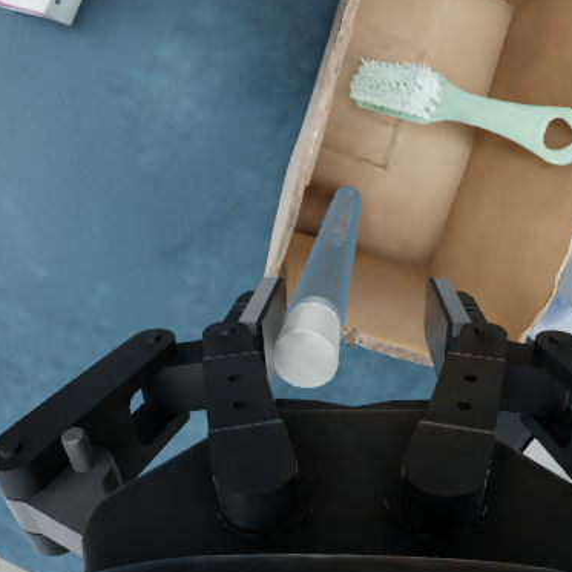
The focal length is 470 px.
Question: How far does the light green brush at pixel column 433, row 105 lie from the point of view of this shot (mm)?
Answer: 250 millimeters

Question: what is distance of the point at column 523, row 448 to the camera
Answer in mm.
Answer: 423 millimeters

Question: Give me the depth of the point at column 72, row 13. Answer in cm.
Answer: 28.1 centimeters

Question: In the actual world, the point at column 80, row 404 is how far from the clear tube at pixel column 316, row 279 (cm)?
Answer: 9.7 centimeters

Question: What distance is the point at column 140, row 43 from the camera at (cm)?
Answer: 29.7 centimeters

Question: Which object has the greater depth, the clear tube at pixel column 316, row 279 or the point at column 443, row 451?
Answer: the clear tube at pixel column 316, row 279

